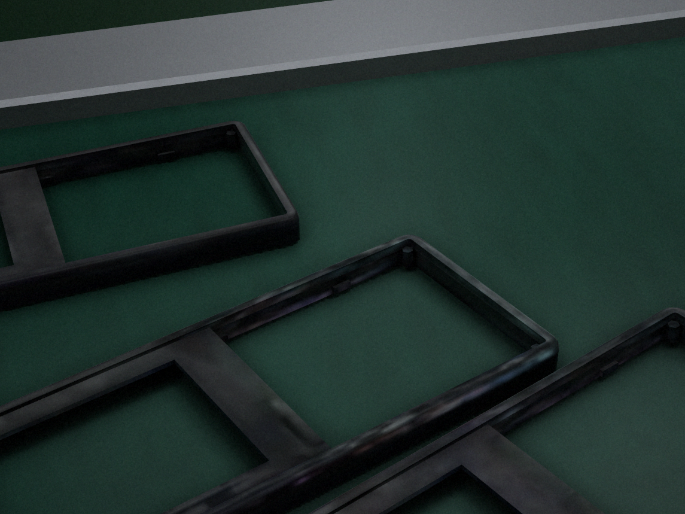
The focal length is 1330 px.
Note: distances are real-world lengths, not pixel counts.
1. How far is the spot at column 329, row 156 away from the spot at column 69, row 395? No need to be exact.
~11 cm
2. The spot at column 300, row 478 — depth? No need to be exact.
~24 cm
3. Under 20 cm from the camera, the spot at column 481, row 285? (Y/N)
N
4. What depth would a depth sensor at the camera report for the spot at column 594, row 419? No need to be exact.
~26 cm
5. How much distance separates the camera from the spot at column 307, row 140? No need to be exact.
~35 cm
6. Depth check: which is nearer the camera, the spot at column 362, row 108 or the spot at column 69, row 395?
the spot at column 69, row 395
